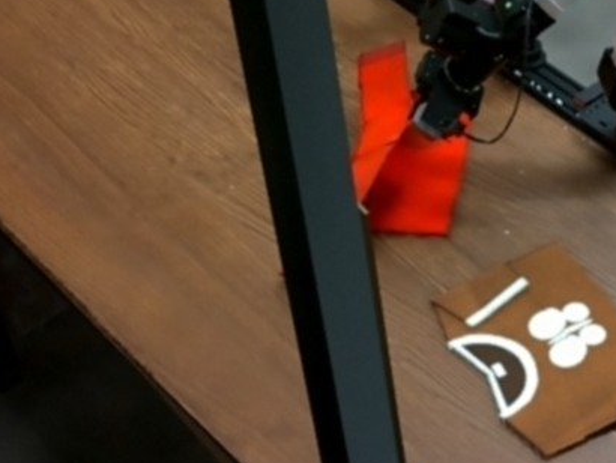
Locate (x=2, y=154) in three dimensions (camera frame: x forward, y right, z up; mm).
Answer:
(2954, -469, 120)

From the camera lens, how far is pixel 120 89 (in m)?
3.031

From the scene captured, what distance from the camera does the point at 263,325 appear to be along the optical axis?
8.591 feet

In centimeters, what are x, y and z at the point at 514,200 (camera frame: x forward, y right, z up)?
(273.1, 30.0, 4.5)

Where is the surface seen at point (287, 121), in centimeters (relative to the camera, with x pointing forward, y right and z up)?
(135.9, -1.4, 7.9)

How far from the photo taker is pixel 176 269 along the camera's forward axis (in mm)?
2720

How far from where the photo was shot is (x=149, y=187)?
2855 millimetres

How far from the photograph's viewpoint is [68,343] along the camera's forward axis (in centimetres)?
369.4

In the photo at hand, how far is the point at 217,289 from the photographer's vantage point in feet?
8.796

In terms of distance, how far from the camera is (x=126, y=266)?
2.738 m

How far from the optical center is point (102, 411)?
140.03 inches

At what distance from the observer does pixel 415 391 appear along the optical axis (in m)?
2.495
